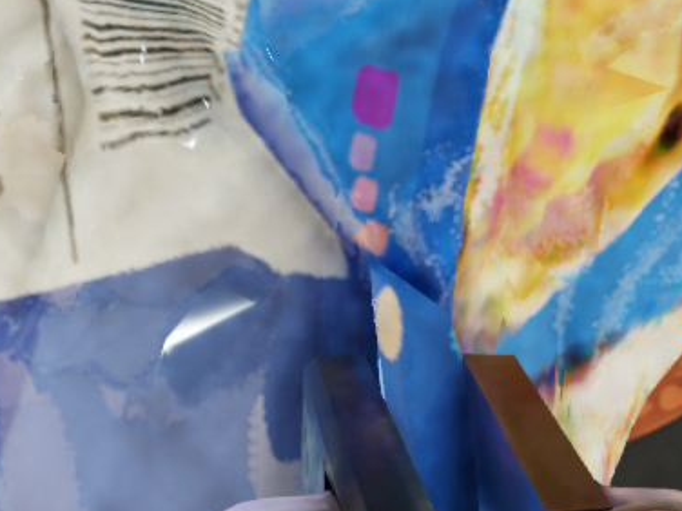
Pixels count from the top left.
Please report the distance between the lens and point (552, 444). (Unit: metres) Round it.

0.15

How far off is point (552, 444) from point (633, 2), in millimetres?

57

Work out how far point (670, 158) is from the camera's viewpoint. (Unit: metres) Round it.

0.19

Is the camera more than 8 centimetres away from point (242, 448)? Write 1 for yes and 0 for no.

1

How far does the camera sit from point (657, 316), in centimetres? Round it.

20

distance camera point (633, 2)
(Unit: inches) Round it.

7

